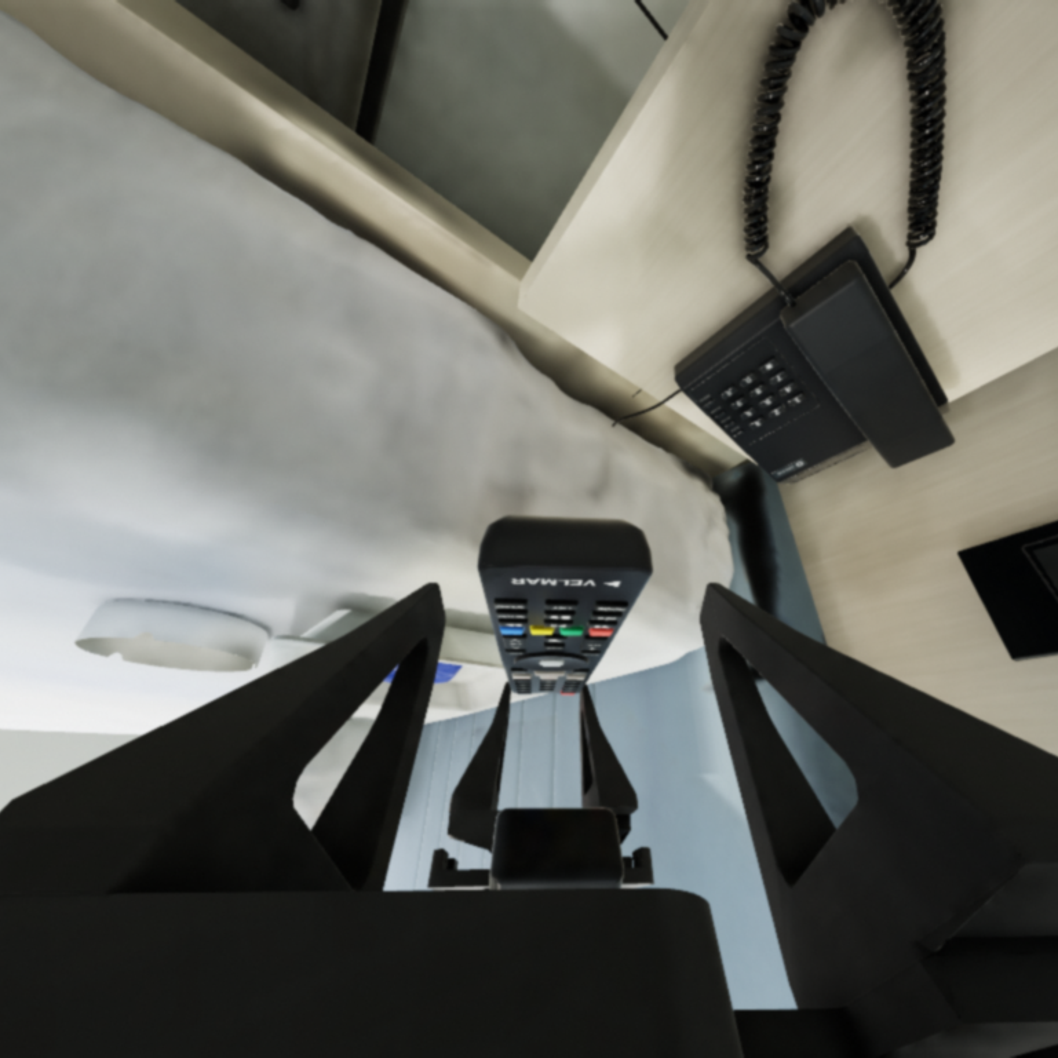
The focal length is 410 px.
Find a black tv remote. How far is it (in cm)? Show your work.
Pixel: (547, 612)
Opposite edges: (486, 603), (632, 607)
Size in the image = √((632 - 486)² + (607 - 603)²) = 146 px
True size ≈ 4.5 cm
Distance from the camera = focal length · true size / size in the image = 410 · 4.5 / 146 = 12.6 cm
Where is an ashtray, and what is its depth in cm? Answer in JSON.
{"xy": [237, 642], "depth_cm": 33.6}
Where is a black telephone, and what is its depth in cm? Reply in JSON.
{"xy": [885, 413], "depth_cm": 31.2}
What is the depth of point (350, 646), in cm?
7.5
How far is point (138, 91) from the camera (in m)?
0.244
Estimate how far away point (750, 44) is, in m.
0.198
